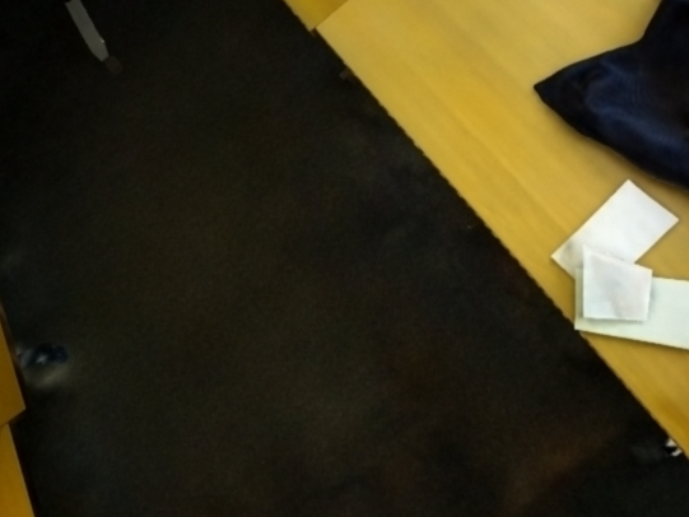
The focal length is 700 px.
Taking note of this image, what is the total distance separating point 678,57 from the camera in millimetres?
1244

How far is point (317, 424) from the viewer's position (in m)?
2.090

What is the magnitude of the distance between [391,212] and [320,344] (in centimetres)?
47.8

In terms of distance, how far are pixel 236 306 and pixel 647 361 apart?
1473 mm

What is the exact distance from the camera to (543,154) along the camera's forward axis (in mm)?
1323

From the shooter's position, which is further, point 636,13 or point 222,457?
point 222,457

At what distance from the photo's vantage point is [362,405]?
2.059 meters

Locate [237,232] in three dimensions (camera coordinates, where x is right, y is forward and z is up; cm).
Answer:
(-36.9, 243.1, 9.0)

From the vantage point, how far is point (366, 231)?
2.250 m

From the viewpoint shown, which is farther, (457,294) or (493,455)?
(457,294)

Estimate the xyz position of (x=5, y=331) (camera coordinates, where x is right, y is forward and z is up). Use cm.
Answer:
(-79.1, 165.8, -17.1)

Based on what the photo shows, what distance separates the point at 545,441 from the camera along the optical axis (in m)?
1.841

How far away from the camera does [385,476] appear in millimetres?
1965

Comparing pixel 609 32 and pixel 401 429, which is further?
pixel 401 429

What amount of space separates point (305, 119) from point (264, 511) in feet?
4.308

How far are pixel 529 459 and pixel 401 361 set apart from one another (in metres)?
0.452

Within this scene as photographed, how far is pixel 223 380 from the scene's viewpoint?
2.257 m
